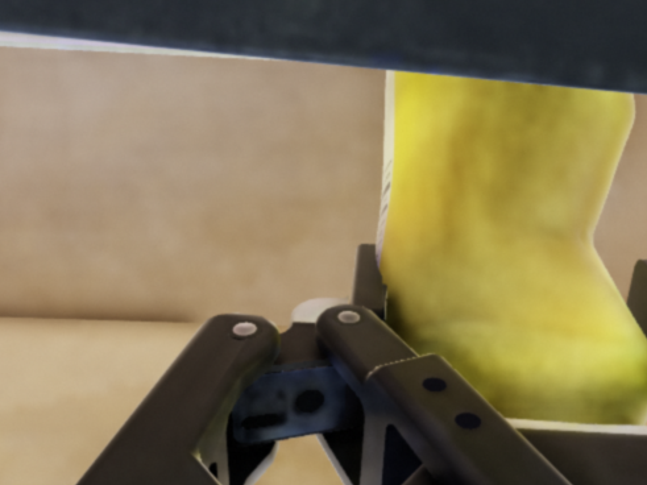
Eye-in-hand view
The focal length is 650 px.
Operator: What's the camera's distance to the spot at <16, 305> (m)? A rough figure will do. Just the number.
Robot: 0.26
Operator: Of the spot at <616, 378> and the spot at <117, 276>, which is a longer way from the camera?
Robot: spot at <117, 276>
Operator: How long would a straight line from the spot at <117, 276> to the spot at <95, 90> be (m)? A rough figure will do. Just the number.
Robot: 0.07
